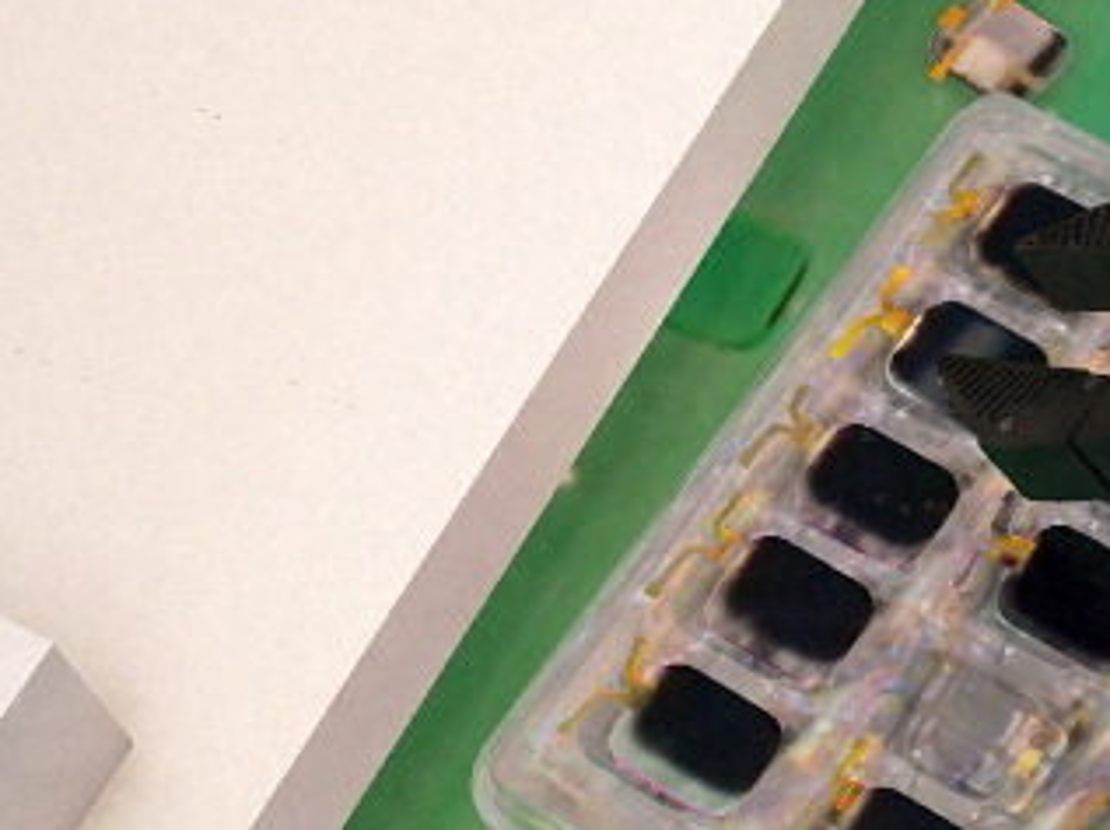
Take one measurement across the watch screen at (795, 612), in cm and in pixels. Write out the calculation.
Physical span ≈ 4.5 cm
Endpoints: (729, 573), (853, 647)
Span in the image = √((853 - 729)² + (647 - 573)²) = 144 px
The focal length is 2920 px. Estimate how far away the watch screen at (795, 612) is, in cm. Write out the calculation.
Depth = focal length · physical span / span in the image = 2920 · 4.5 / 144 = 91.2 cm
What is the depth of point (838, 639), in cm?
86.4
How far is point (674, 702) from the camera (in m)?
0.86
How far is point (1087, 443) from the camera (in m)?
0.78
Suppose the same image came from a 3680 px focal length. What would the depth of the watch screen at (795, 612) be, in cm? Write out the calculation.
Depth = focal length · physical span / span in the image = 3680 · 4.5 / 144 = 115.0 cm
